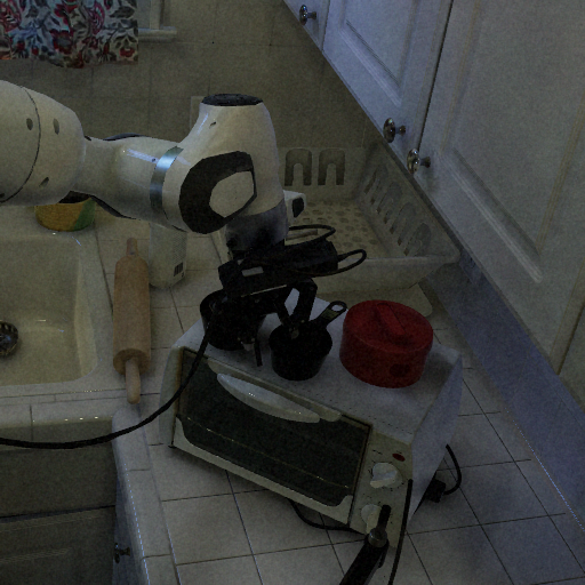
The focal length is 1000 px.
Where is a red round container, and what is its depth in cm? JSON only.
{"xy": [394, 347], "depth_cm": 130.7}
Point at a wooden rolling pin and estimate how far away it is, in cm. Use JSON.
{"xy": [133, 299], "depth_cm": 165.9}
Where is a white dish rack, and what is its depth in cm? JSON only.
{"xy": [382, 274], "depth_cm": 178.8}
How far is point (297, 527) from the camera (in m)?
1.38
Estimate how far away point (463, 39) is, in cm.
107.5
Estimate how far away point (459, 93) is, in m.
1.10
